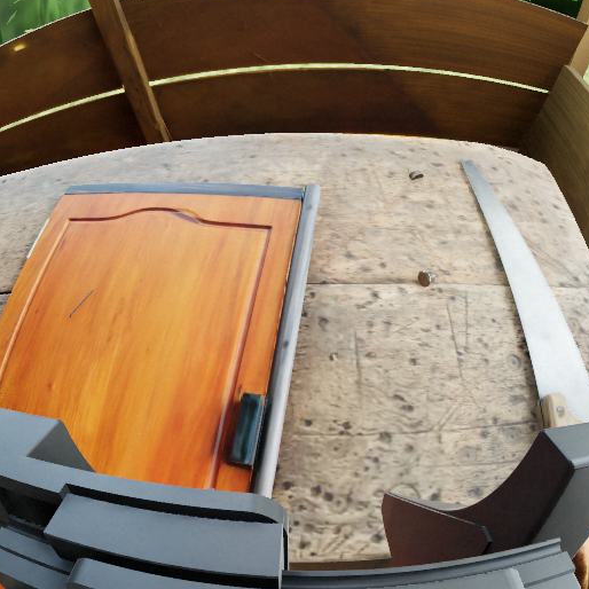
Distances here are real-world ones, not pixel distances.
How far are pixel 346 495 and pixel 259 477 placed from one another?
0.303 ft

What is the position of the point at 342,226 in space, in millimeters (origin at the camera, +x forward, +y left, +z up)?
(500, -65, 93)

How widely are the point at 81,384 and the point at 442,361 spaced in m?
0.424

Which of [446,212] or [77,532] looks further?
[446,212]

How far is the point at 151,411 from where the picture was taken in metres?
0.364

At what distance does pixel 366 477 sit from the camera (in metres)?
0.343

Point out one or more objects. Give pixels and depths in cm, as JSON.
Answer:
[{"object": "hand saw", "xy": [562, 366], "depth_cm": 37.6}]

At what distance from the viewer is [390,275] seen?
0.460 meters

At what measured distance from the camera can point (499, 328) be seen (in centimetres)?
41.6

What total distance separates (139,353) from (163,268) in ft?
0.381

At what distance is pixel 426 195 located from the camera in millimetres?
530

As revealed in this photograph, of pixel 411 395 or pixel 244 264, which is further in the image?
pixel 244 264

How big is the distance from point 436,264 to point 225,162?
36.6cm

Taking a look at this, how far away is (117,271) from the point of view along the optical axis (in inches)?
18.01

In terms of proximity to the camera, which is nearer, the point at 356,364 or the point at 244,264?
the point at 356,364

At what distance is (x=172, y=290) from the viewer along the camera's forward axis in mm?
438

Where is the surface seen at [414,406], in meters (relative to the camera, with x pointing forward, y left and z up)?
(0.377, -0.131, -0.120)

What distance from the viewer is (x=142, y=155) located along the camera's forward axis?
0.608 meters
